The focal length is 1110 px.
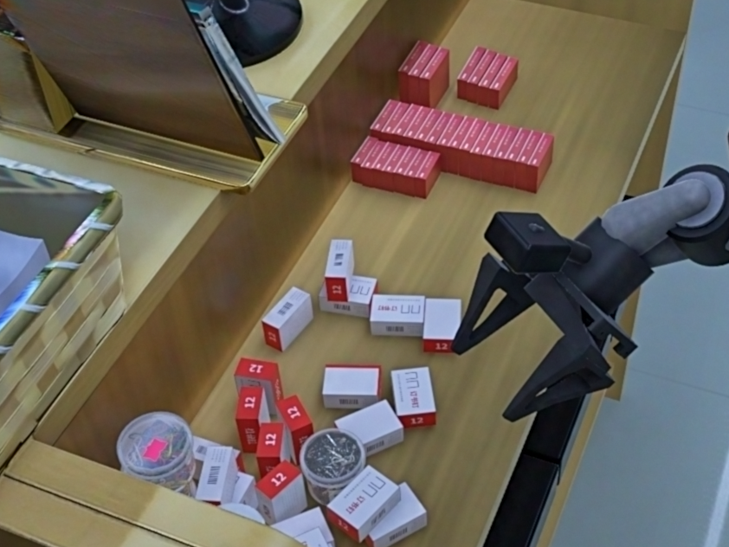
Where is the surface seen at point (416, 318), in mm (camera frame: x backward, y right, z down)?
(-1072, 50, 43)

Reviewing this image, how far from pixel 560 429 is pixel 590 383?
529 millimetres

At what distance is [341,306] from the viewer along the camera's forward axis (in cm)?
110.2

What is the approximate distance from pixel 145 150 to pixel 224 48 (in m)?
0.14

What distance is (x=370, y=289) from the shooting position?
1.10m

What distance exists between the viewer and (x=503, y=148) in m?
1.21

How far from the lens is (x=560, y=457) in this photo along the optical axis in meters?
1.26

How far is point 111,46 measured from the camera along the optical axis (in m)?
0.70

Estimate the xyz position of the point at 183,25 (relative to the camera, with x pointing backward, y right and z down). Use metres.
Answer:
(-0.640, -0.104, -0.142)

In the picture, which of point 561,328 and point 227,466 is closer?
point 561,328

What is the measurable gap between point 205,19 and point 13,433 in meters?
0.25

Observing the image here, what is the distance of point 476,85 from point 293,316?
41.1cm

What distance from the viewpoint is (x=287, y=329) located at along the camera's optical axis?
106.8cm

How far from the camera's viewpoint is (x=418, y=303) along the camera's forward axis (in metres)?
1.08

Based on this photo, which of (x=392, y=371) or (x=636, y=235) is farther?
(x=392, y=371)

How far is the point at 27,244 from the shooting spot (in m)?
0.64

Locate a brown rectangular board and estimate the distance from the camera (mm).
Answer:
(111,85), 747 mm

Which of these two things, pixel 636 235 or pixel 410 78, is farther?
pixel 410 78
